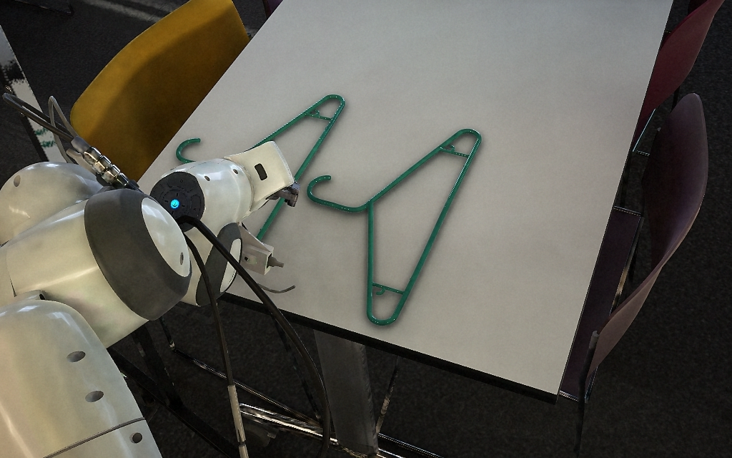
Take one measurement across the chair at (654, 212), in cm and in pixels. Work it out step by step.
True span ≈ 53.3 cm
Endpoints: (564, 398), (703, 112)
Span in the image = sqrt((703 - 564)^2 + (398 - 112)^2) = 318 px
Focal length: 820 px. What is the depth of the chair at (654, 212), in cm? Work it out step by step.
Distance = focal length * true span / span in the image = 820 * 53.3 / 318 = 137.4 cm
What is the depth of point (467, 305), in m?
1.154
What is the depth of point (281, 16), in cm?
165.0
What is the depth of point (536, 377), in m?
1.072
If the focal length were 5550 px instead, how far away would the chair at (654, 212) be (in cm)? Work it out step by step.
Distance = focal length * true span / span in the image = 5550 * 53.3 / 318 = 930.2 cm
